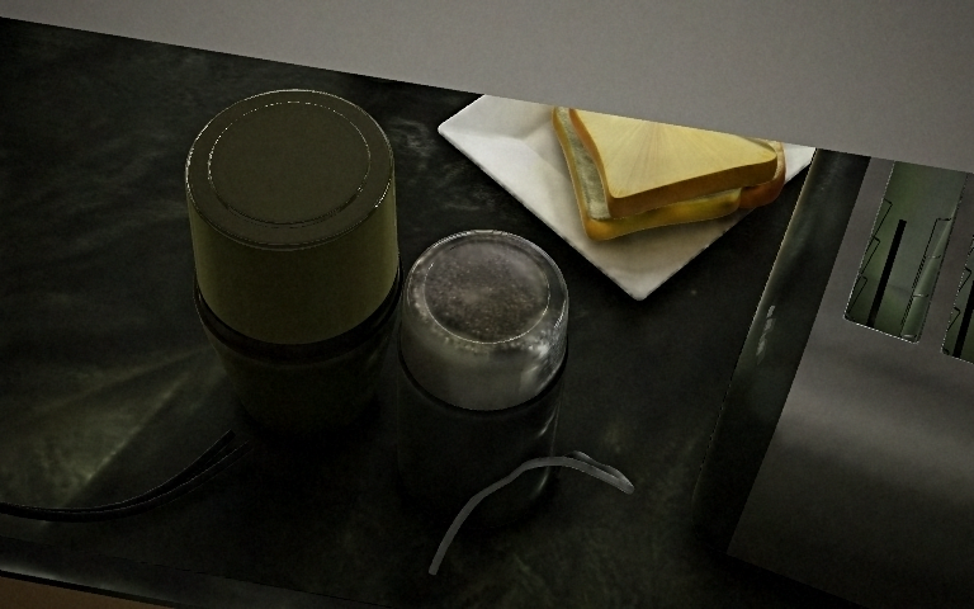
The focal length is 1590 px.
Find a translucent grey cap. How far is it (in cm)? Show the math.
Pixel: (509, 341)
Opposite edges: (484, 229), (484, 409)
Size in pixels = 409 - 229 = 180 px
Real size ~ 9.0 cm
Distance from the camera = focal length * real size / size in pixels = 1590 * 9.0 / 180 = 79.5 cm
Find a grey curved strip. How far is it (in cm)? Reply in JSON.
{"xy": [614, 480], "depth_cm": 80.9}
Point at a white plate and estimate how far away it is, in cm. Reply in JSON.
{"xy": [641, 264], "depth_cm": 98.2}
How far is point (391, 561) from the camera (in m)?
0.881
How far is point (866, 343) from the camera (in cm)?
75.1
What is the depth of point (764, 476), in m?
0.797
